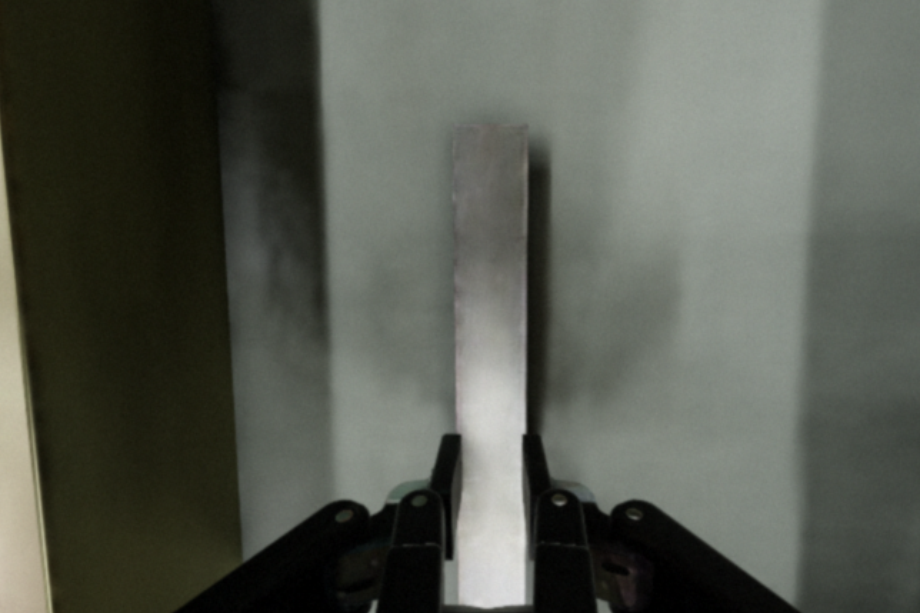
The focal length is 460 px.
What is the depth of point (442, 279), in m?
0.175
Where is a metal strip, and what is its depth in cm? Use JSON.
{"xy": [500, 423], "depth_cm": 16.4}
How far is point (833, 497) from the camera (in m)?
0.180
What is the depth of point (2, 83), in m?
0.098
